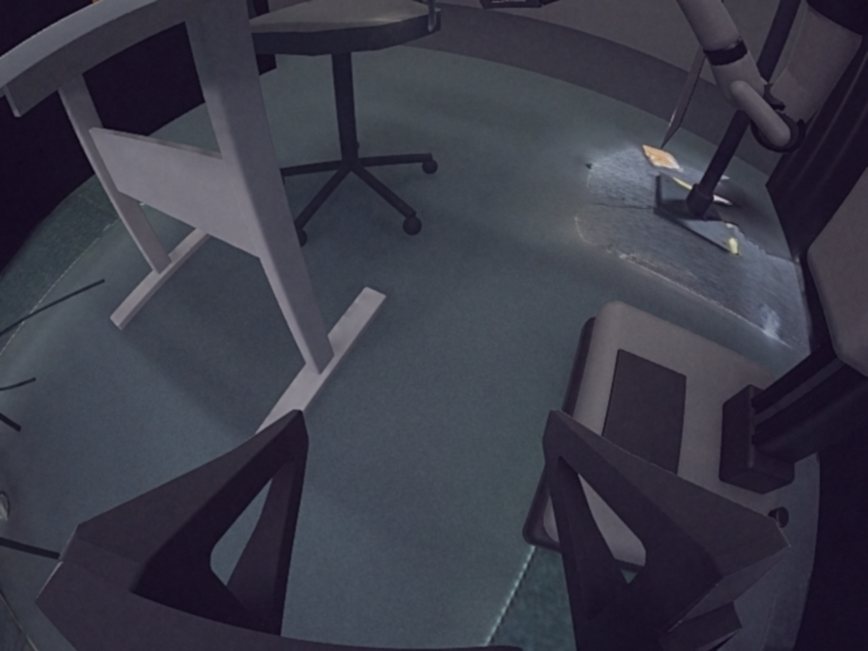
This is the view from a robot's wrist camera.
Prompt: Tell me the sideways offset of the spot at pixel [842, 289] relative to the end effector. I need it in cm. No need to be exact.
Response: right 41 cm

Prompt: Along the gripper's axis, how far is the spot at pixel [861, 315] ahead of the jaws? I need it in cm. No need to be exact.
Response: 8 cm

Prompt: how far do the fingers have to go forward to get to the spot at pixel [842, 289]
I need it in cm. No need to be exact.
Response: 12 cm

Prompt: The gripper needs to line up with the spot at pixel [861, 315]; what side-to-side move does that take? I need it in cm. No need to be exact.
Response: right 40 cm

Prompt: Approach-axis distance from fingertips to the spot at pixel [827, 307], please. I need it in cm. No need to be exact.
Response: 13 cm

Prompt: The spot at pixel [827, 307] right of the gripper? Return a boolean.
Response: true

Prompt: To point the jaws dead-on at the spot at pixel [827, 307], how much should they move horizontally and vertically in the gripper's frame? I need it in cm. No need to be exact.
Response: right 41 cm, then down 2 cm

